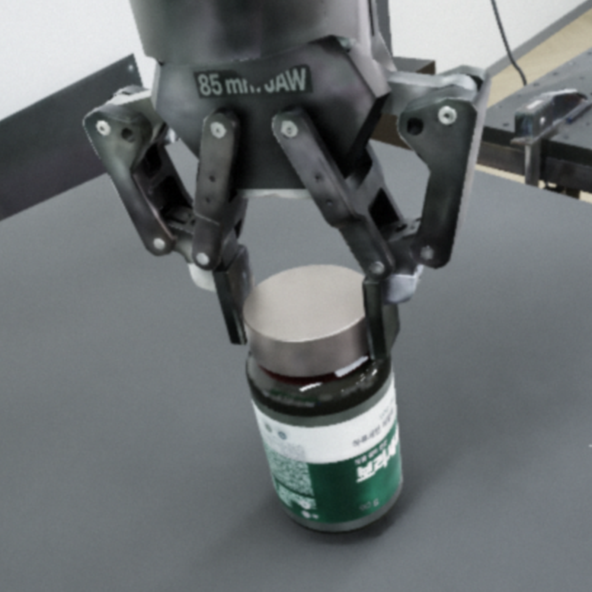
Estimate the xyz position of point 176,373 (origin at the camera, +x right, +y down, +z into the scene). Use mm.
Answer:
(-79, 51, 480)

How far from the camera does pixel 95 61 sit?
5.359 ft

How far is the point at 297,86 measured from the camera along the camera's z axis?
0.240m

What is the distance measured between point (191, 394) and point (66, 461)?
0.282ft

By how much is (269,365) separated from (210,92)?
10.5 cm

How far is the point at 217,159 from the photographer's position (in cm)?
25.9

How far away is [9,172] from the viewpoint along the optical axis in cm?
144.4

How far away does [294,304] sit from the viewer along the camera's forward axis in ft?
0.987

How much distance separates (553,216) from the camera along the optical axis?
568 millimetres

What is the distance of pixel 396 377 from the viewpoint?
442 mm

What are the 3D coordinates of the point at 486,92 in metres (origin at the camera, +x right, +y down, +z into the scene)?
(0.058, -0.061, 0.236)

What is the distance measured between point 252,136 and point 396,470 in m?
0.169

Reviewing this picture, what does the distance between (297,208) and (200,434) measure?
10.80 inches

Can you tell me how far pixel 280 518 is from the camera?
36.4 centimetres

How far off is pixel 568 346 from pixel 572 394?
4.3 cm

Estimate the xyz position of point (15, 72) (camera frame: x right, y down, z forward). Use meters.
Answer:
(-0.552, -0.434, 1.505)

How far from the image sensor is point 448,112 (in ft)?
0.741
